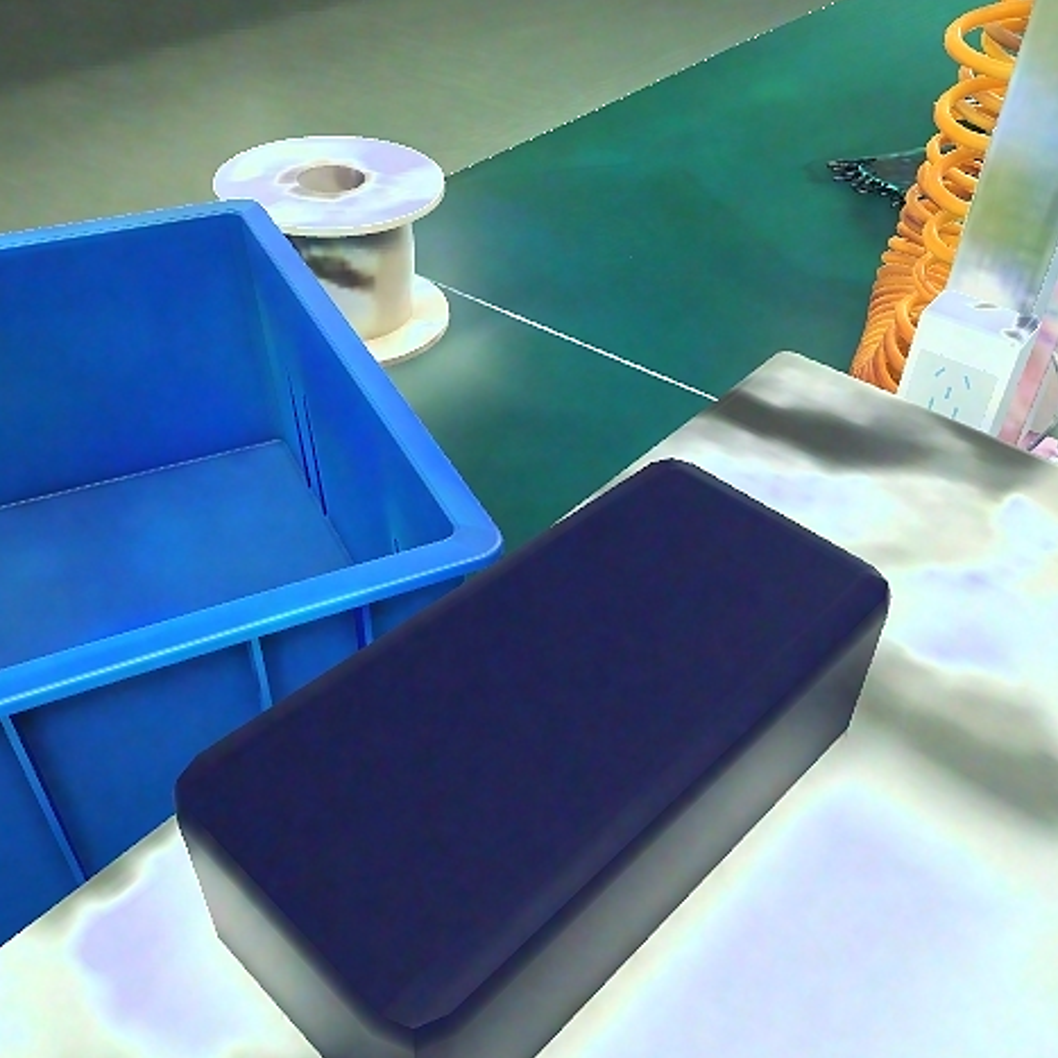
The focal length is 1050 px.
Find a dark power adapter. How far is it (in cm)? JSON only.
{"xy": [329, 839], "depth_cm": 11.3}
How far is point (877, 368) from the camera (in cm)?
69.6
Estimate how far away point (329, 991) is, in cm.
10.5
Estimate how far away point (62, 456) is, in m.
0.630
